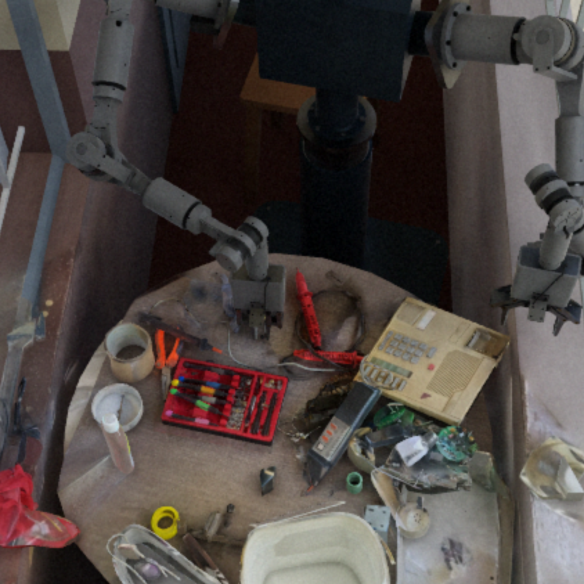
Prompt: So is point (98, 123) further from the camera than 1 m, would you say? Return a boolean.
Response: true

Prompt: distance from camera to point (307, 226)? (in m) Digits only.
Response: 2.45

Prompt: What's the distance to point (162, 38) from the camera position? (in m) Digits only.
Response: 3.21

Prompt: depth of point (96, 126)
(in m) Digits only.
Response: 1.85

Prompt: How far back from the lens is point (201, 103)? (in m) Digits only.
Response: 3.49

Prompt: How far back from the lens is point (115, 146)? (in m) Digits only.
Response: 1.86

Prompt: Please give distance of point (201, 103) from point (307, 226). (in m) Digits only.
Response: 1.19

